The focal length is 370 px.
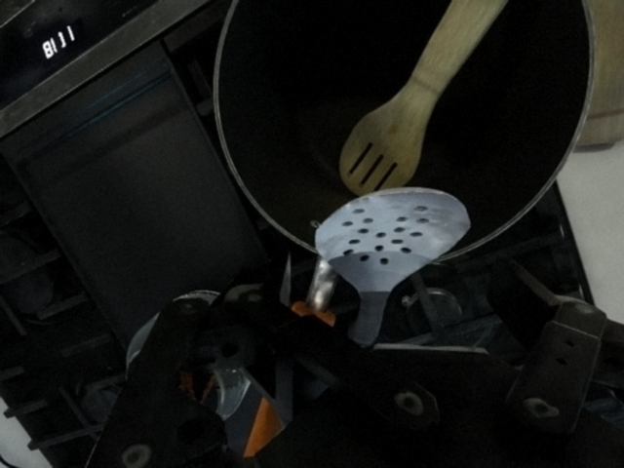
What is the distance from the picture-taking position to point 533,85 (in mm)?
223

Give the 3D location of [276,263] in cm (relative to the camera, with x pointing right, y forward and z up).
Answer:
(-1.4, 14.1, -1.1)

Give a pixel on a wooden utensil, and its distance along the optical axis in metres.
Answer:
(409, 122), 0.259 metres

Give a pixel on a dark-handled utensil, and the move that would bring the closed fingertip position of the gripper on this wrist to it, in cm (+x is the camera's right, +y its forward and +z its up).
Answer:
(381, 204), offset (-0.6, -2.5, 2.5)

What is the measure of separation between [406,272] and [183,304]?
0.465 ft

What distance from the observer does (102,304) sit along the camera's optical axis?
44.1 cm

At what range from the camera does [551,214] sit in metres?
0.328

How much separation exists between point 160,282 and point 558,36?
408 mm

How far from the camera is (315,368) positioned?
0.084 m

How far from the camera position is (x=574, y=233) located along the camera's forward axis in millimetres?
346

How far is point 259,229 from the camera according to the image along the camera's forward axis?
0.369 metres

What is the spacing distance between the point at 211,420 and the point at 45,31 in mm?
479

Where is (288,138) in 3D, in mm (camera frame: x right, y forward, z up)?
(-20, 311, 81)

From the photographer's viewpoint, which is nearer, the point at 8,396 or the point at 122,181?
the point at 122,181

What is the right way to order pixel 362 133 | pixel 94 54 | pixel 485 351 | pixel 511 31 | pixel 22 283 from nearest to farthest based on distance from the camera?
pixel 485 351 < pixel 511 31 < pixel 362 133 < pixel 94 54 < pixel 22 283

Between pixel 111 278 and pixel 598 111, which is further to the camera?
pixel 111 278

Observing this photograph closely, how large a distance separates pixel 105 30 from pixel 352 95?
0.849 ft

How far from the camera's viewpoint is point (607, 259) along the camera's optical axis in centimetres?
34.8

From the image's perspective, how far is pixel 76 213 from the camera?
41.0 cm
